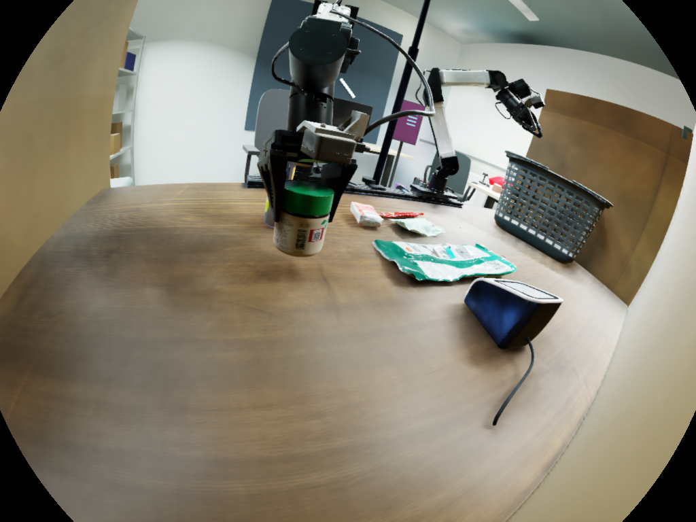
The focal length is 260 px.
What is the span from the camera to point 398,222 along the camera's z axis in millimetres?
565

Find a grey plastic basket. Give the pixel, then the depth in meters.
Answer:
(526, 234), 0.765 meters

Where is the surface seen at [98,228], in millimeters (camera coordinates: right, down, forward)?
(-453, -58, 316)

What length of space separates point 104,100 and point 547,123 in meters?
1.704

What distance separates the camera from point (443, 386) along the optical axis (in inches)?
9.14

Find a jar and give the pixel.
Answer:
(293, 241)

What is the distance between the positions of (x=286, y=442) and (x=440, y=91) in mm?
944

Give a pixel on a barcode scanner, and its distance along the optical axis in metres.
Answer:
(530, 307), 0.248 metres

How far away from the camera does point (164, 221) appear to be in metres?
0.390

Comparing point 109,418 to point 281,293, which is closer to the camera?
point 109,418

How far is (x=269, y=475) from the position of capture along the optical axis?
132 millimetres

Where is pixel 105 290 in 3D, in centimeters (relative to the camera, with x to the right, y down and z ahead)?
(-29.8, 3.6, 22.0)

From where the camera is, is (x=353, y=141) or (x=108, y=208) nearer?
(x=353, y=141)

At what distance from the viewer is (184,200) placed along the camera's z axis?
0.481m

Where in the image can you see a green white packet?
(423, 266)

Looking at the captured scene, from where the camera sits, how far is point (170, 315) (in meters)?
0.229

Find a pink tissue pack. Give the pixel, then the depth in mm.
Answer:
(362, 217), 523 mm

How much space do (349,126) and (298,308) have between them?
20.2cm

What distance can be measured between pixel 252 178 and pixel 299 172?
12.9cm

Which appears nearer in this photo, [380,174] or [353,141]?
[353,141]

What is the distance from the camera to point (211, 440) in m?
0.141

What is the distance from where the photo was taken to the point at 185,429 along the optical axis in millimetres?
140
